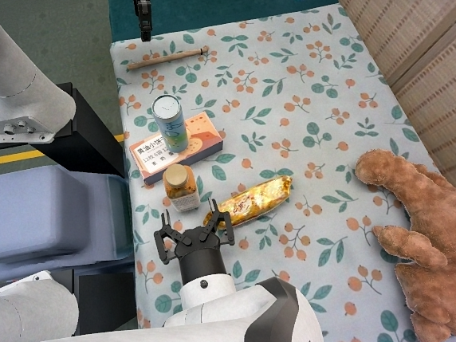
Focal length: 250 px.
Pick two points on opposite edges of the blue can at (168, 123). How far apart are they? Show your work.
Physical span ≈ 5.0 cm
Edge pixels: (158, 127), (184, 119)
Span in pixels = sqrt((184 - 158)^2 + (127 - 119)^2) = 27 px
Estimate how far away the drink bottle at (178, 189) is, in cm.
46.0
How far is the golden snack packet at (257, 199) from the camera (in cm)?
53.3
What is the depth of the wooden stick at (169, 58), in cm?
70.5
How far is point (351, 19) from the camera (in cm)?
88.4
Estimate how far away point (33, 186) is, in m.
0.606
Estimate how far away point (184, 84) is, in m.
0.707
